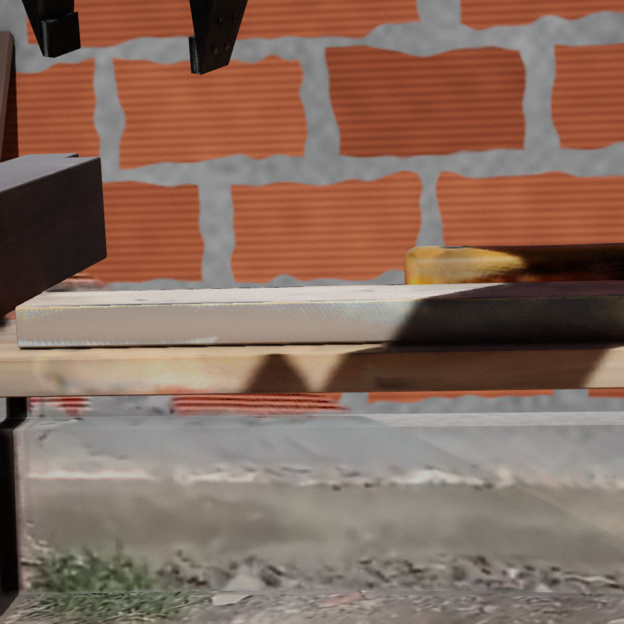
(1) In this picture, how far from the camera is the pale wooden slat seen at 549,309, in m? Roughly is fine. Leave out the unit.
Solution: 1.0
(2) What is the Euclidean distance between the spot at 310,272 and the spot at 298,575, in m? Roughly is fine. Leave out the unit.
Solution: 0.4
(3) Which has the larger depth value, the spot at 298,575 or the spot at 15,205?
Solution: spot at 298,575
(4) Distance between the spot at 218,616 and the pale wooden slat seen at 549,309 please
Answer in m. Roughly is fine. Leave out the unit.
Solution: 1.8
